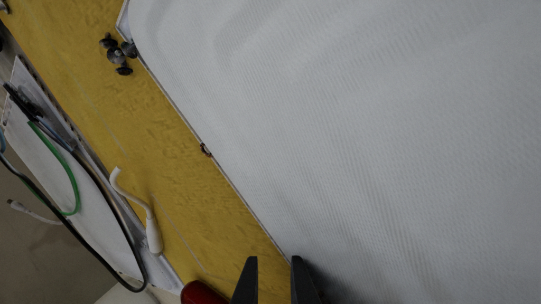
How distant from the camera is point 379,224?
8.0 centimetres

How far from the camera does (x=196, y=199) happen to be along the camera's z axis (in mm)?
161

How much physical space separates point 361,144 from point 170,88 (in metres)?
0.067

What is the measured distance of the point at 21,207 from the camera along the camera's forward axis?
1.312 ft

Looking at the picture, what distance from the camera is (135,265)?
298mm

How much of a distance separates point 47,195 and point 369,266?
1.830 feet

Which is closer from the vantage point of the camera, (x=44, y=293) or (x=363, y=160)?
(x=363, y=160)

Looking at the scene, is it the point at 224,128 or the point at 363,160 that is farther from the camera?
the point at 224,128

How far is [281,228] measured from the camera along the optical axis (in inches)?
4.34

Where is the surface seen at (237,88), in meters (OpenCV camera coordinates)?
(-0.009, -0.017, 0.086)

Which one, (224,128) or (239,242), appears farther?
(239,242)

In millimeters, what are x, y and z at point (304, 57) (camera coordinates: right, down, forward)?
(7, -20, 67)

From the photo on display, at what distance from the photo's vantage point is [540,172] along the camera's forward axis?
51 mm

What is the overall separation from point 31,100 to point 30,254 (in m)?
0.375

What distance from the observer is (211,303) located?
0.671 feet

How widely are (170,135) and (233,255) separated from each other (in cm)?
7.2

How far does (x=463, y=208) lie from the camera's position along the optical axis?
0.206 ft
